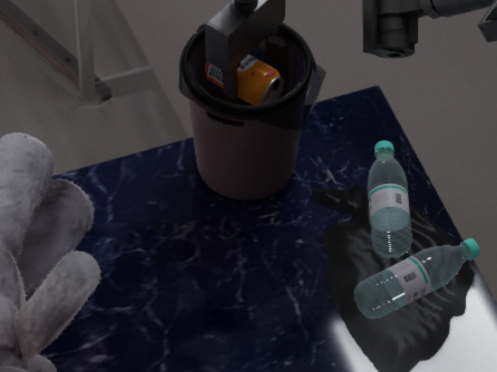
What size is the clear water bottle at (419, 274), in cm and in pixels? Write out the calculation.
Actual size ≈ 20.0 cm
Edge pixels: (357, 306), (470, 249)
Size in pixels = sqrt((470 - 357)^2 + (306 - 249)^2) = 127 px
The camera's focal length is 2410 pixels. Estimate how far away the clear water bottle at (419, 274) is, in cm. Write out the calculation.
Depth = focal length * actual size / size in pixels = 2410 * 20.0 / 127 = 379.5 cm
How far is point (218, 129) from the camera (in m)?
3.73
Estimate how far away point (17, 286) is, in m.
3.53
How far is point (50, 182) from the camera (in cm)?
374.7
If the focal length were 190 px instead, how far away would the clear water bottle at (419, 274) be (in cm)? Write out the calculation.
Depth = focal length * actual size / size in pixels = 190 * 20.0 / 127 = 29.9 cm
